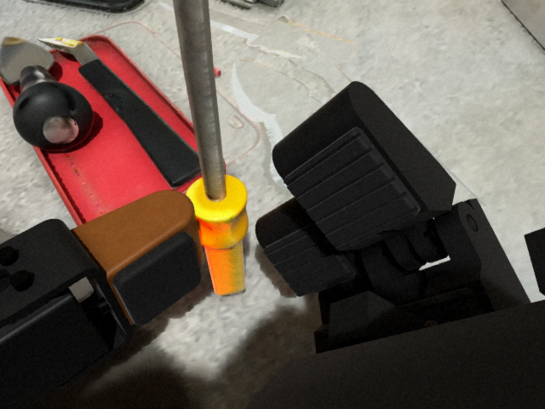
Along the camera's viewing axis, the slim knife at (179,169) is 7.5in out.
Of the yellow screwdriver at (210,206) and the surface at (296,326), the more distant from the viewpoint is the surface at (296,326).
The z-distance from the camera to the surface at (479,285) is 2.9in.
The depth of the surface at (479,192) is 7.8in.
